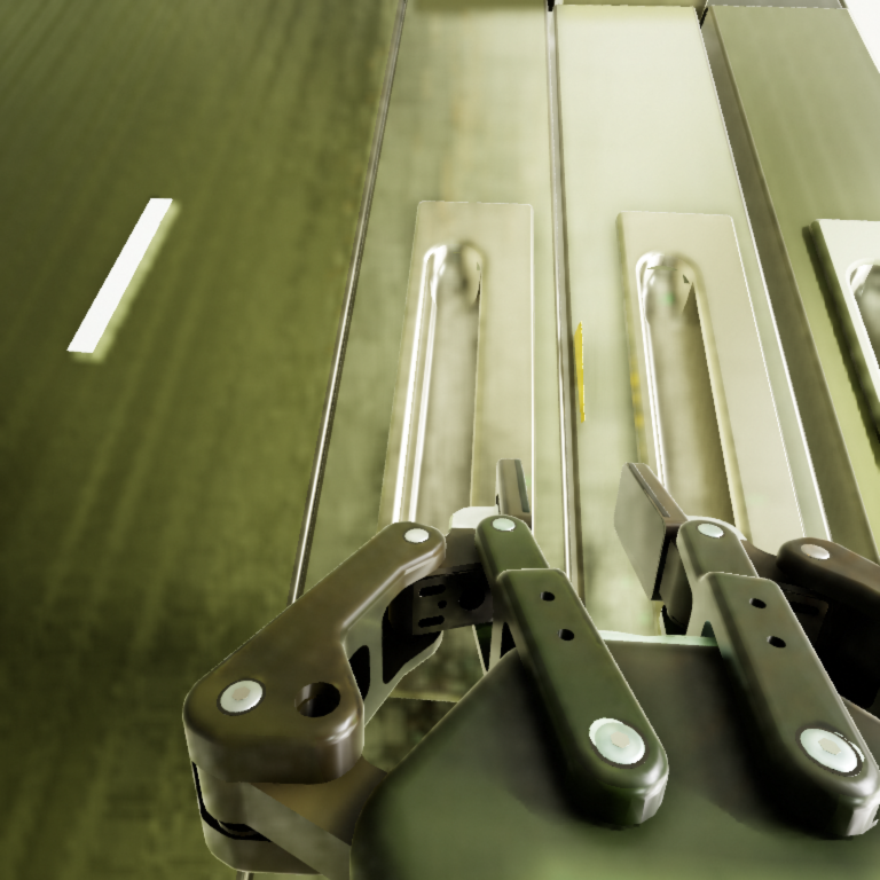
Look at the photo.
Which way should you move, and how far in each direction, so you point directly at the spot at pixel (393, 57)?
A: 3.1 in to the right, then 6.3 in down B: 3.1 in to the right, then 6.3 in up C: 3.1 in to the left, then 6.3 in down D: 3.1 in to the left, then 6.3 in up
Answer:
D: 3.1 in to the left, then 6.3 in up
Sideways distance, fingertips to the spot at pixel (120, 222)?
A: 7.5 in to the left B: 7.5 in to the right
Answer:
A: 7.5 in to the left
Hey, is the hand aimed at the spot at pixel (651, 441) to within about 2 in?
A: No B: Yes
Answer:
B: Yes
Moving forward 13 in along where it's aimed, does the hand stay short of the spot at pixel (393, 57)?
A: No B: Yes
Answer:
A: No
Guess how far the spot at pixel (651, 441) is from the lens.
A: 16.7 in B: 11.2 in C: 5.1 in D: 7.6 in
Answer:
D: 7.6 in
